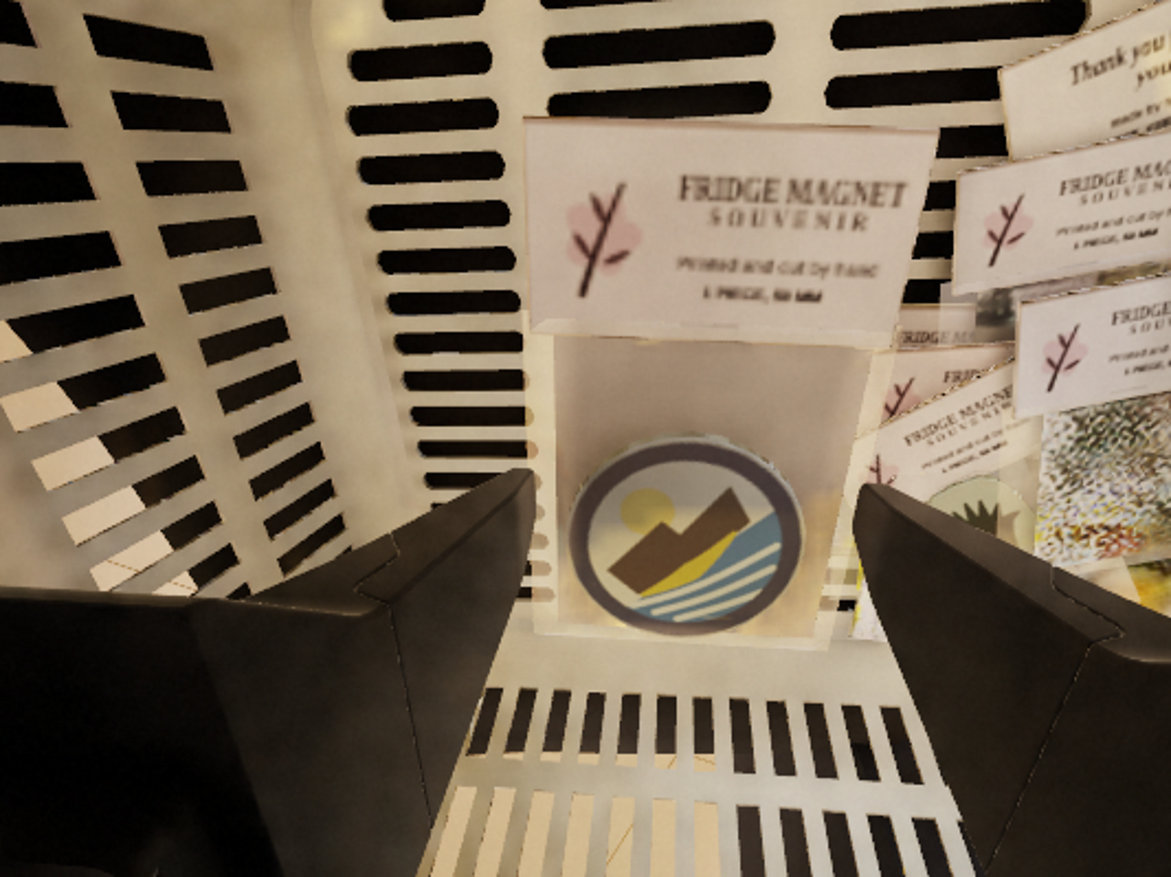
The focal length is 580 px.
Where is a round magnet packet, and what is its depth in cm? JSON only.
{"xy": [741, 423], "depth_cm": 9.9}
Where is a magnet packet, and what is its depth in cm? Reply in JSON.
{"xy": [1106, 192], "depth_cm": 14.6}
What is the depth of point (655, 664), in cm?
22.3
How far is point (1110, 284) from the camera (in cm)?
15.0
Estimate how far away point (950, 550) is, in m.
0.078
